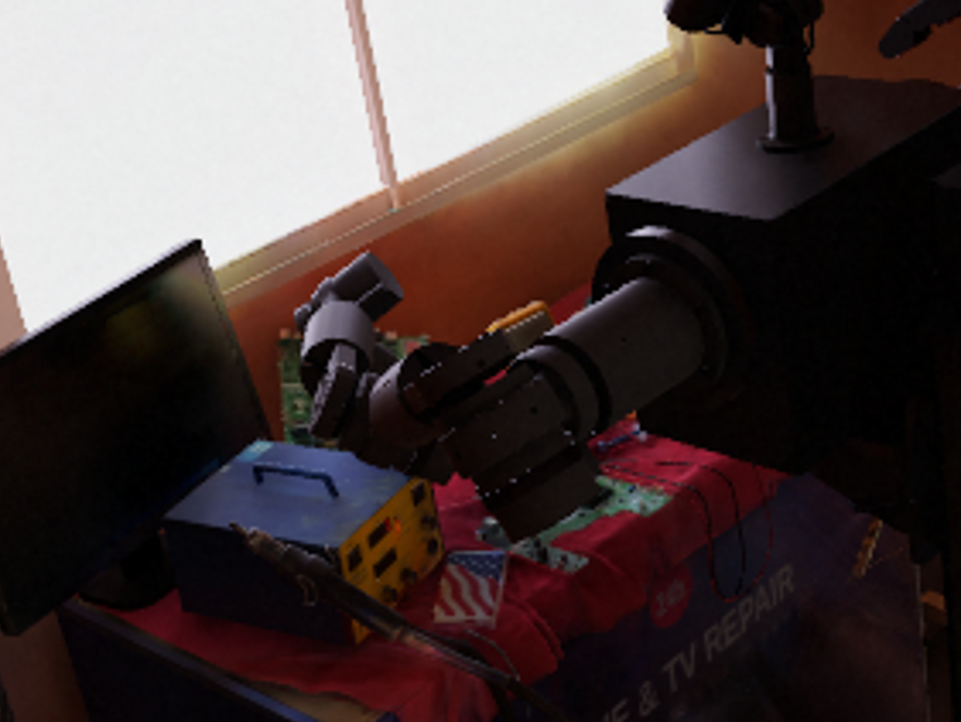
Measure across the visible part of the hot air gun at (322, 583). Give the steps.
True span ~ 22.2 cm
Endpoints: (229, 520), (399, 634)
Apparent span = sqrt((399 - 229)**2 + (634 - 520)**2) = 205 px
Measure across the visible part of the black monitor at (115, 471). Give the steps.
True span ~ 37.4 cm
Endpoints: (49, 318), (170, 595)
Apparent span = sqrt((170 - 49)**2 + (595 - 318)**2) = 302 px
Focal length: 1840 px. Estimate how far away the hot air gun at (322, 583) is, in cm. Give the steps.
Depth = focal length * true span / apparent span = 1840 * 22.2 / 205 = 199.3 cm
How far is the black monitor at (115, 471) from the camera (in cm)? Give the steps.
Depth = focal length * true span / apparent span = 1840 * 37.4 / 302 = 227.9 cm
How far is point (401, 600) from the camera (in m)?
2.125
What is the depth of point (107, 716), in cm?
232.0
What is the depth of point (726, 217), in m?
1.521
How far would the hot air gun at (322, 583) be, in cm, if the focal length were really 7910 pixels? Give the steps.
Depth = focal length * true span / apparent span = 7910 * 22.2 / 205 = 856.6 cm
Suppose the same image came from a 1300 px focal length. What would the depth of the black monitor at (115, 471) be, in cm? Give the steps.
Depth = focal length * true span / apparent span = 1300 * 37.4 / 302 = 161.0 cm
